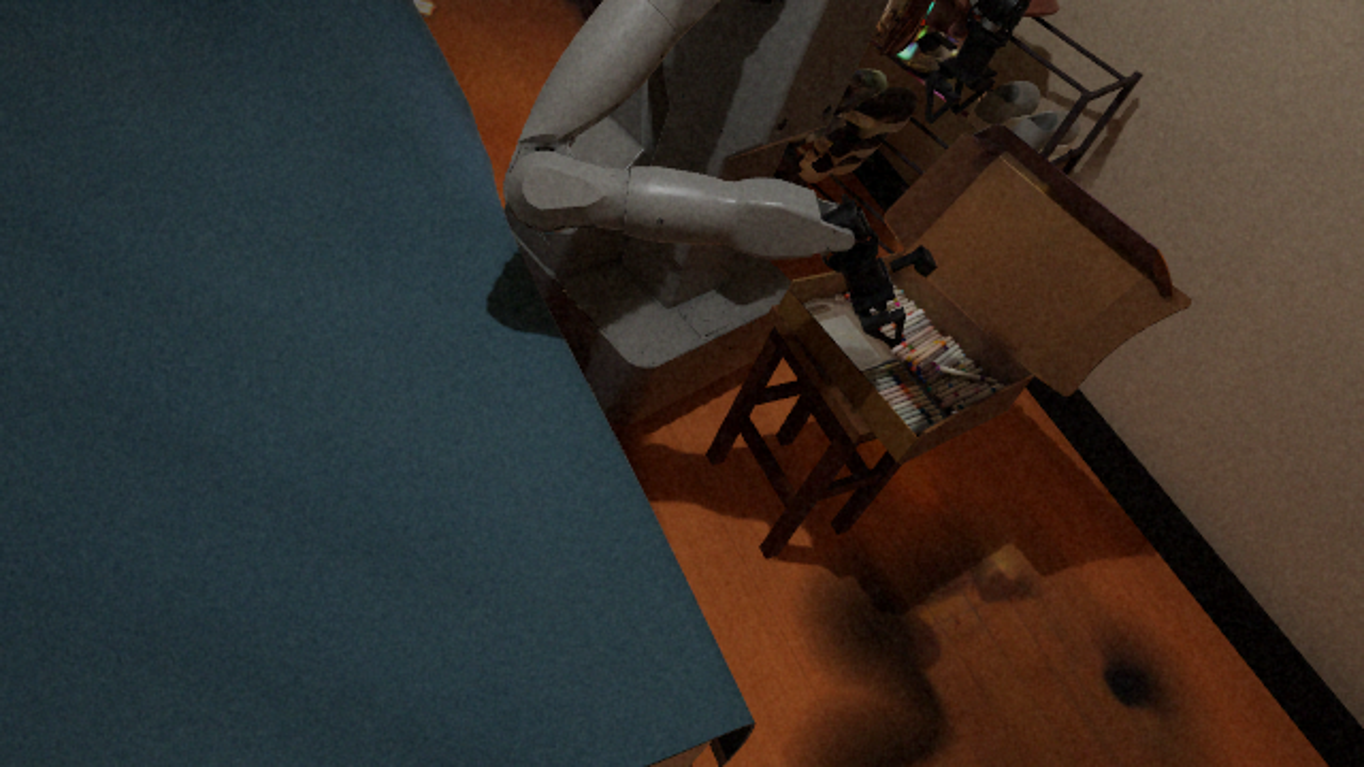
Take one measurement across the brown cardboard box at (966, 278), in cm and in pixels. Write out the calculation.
Real size ≈ 45.8 cm
Endpoints: (901, 196), (1055, 391)
Apparent size = √((1055 - 901)² + (391 - 196)²) = 248 px
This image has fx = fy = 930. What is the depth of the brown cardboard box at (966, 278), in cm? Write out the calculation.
Distance = focal length × real size / apparent size = 930 × 45.8 / 248 = 171.8 cm
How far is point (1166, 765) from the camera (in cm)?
185.5
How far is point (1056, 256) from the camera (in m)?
1.634
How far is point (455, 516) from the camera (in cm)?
122.5
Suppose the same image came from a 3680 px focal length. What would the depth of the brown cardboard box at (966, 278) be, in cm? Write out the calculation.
Distance = focal length × real size / apparent size = 3680 × 45.8 / 248 = 679.6 cm
